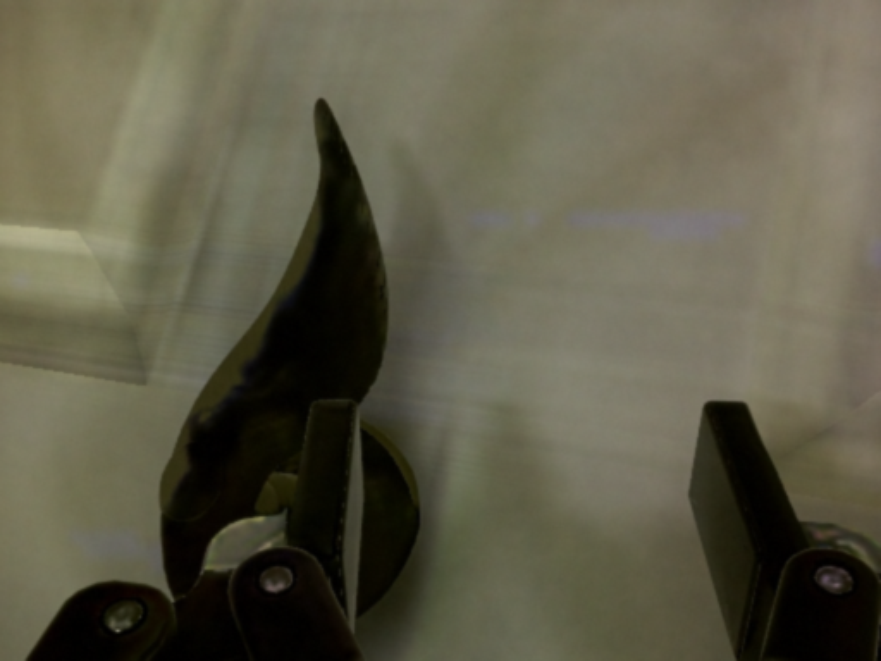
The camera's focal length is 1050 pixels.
Pixel <709, 615> lies roughly 8.5 centimetres from the fingertips.
In the pointing direction, the distance still to close between the jaws and pixel <171, 565> is 2.5 centimetres.
Relative to the camera, pixel <783, 475> sits at a depth of 24.3 centimetres.
With respect to the gripper tips, the lateral displacement of pixel <171, 565> is 7.4 centimetres to the left.
In the plane normal to the approach direction, the tool must move to align with pixel <783, 475> by 6.5 centimetres to the right and 4.5 centimetres down.
